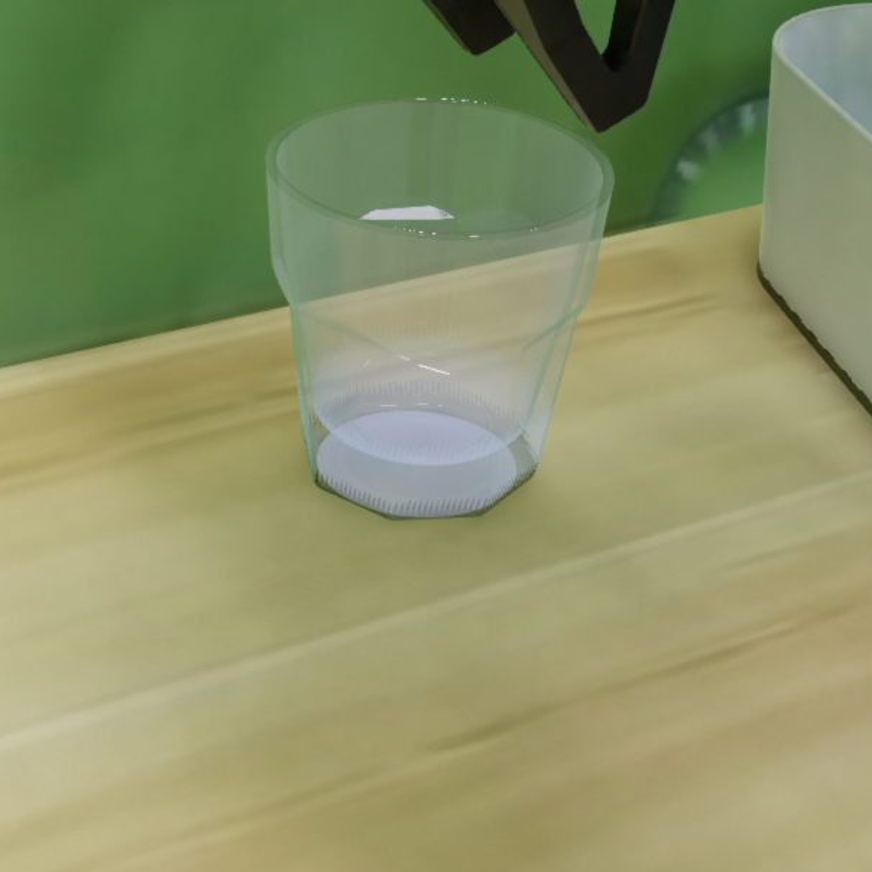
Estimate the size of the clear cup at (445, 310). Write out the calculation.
Physical span ≈ 11.3 cm
Endpoints: (436, 95), (454, 519)
Apparent span = √((454 − 436)² + (519 − 95)²) = 424 px
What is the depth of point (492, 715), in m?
0.44
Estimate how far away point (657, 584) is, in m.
0.48
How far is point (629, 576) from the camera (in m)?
0.48
